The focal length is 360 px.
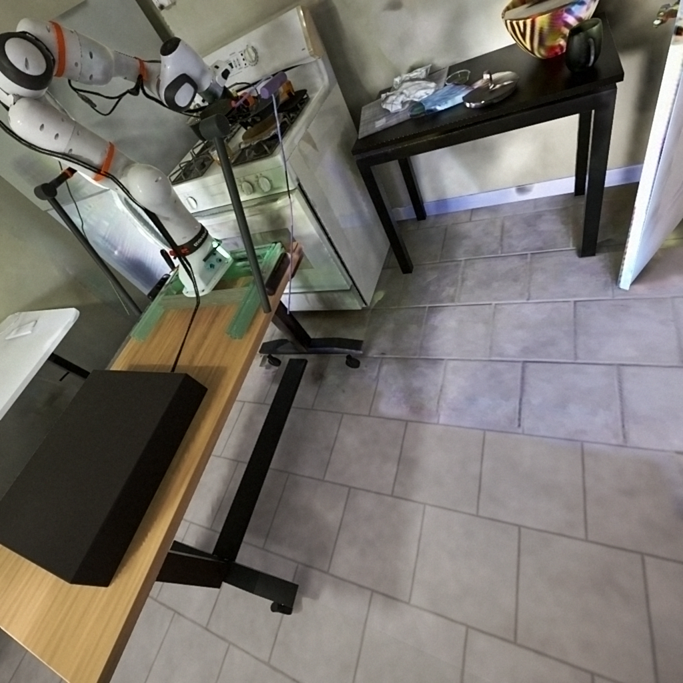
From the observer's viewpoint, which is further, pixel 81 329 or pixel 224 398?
pixel 81 329

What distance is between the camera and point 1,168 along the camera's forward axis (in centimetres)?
172.0

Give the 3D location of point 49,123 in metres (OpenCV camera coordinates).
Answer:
(-0.699, -0.521, 0.867)

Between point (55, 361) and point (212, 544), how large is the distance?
1387 millimetres

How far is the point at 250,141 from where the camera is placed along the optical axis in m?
1.43

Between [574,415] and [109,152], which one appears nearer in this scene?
[109,152]

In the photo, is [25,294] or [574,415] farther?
[25,294]

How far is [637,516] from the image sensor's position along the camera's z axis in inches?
41.42

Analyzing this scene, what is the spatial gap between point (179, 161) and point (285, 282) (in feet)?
3.75

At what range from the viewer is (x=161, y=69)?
106.7cm

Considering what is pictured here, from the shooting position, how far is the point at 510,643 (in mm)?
1010

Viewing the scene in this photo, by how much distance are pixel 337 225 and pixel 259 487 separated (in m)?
1.18

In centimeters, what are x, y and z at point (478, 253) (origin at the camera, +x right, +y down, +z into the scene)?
(71.5, -46.1, 188.8)

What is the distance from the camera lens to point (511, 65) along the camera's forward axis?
135.1cm

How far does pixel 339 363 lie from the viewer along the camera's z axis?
1845mm

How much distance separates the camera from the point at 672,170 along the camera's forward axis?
45.48 inches

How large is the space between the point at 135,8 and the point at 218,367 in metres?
1.76
